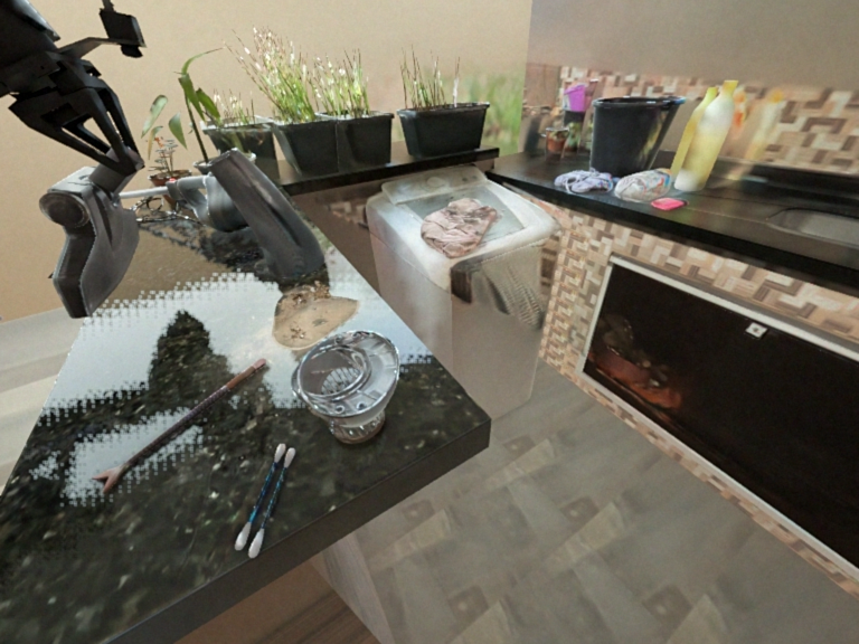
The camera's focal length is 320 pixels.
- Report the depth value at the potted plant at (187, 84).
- Around 743 mm.
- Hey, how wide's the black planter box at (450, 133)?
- Around 318 mm.
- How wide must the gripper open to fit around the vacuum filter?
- Around 85 mm.
